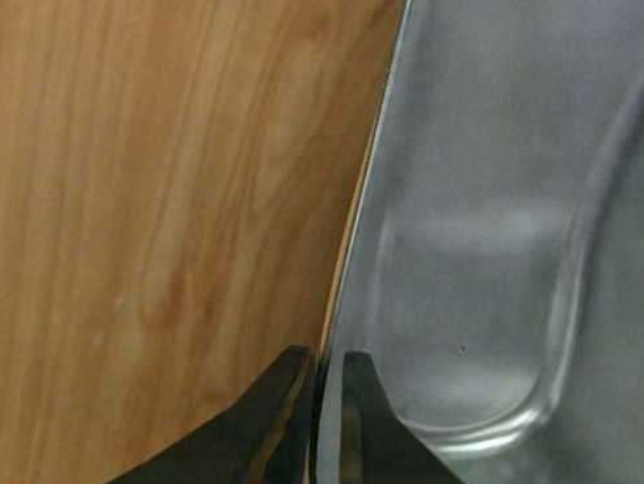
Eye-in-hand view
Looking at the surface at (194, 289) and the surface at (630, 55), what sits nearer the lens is the surface at (630, 55).
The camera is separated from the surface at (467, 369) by 17 centimetres.
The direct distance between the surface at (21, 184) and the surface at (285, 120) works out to 6 centimetres.
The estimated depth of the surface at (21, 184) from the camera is 15 centimetres.
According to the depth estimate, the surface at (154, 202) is 16 centimetres from the camera.
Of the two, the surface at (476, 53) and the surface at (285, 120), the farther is the surface at (285, 120).
